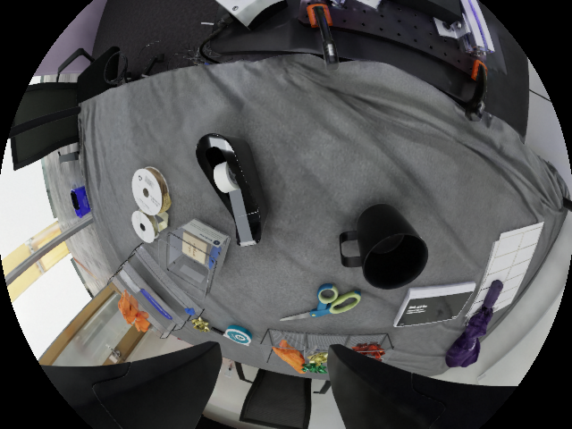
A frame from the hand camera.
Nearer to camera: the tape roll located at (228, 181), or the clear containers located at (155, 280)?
The tape roll.
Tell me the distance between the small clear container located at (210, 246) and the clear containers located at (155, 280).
0.335 meters.
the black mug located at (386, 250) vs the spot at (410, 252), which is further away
The black mug located at (386, 250).
